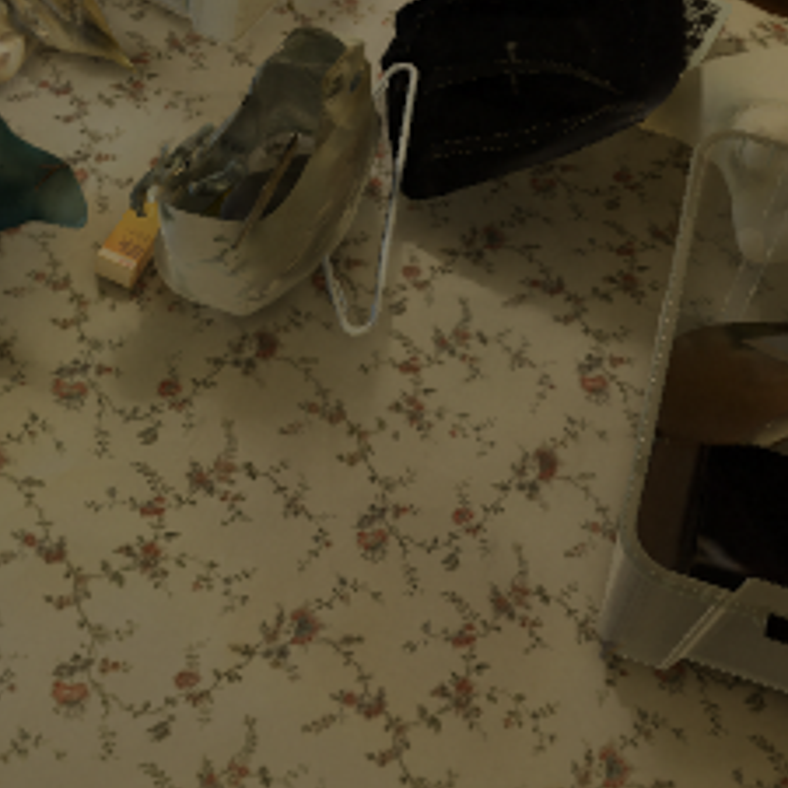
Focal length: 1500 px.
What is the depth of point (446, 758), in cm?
144.8
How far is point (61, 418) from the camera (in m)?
1.67
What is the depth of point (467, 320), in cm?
177.3
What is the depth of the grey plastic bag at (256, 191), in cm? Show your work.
Physical size ≈ 32.8 cm
Opposite edges: (161, 277), (370, 90)
Size in pixels = √((370 − 161)² + (277 − 90)²) = 280 px
Depth = focal length × physical size ÷ size in pixels = 1500 × 32.8 ÷ 280 = 175.7 cm
